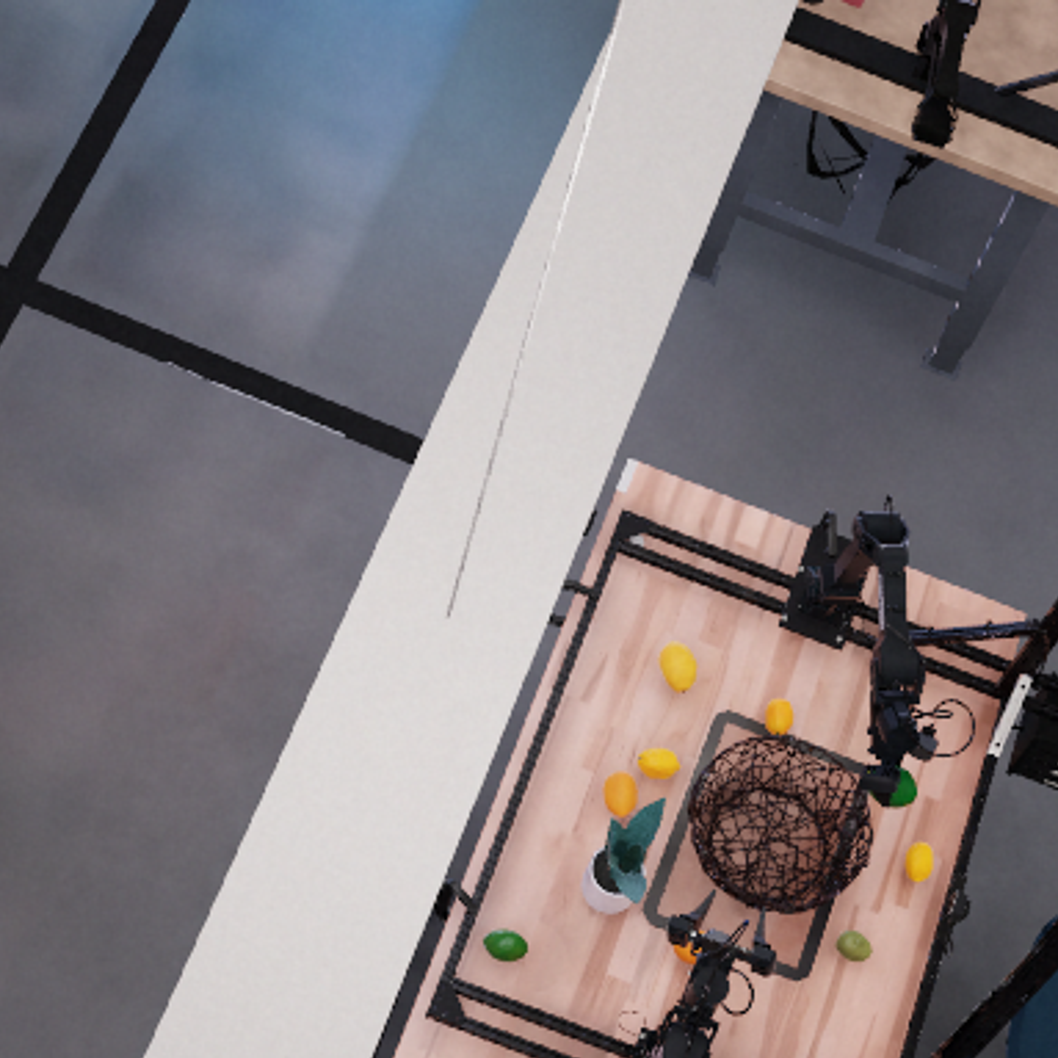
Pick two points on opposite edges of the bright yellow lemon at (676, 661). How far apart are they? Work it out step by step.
Actual size: about 9.1 cm
Opposite edges: (667, 643), (690, 690)
Size in pixels = sqrt((690 - 667)^2 + (690 - 643)^2) = 52 px
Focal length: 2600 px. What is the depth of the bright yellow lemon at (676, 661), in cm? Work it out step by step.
Distance from the camera = focal length * actual size / size in pixels = 2600 * 9.1 / 52 = 455.0 cm
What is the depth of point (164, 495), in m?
5.431
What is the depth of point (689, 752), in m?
4.467
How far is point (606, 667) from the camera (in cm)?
451.3
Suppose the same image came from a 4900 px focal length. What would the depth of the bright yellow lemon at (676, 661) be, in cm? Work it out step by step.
Distance from the camera = focal length * actual size / size in pixels = 4900 * 9.1 / 52 = 857.5 cm
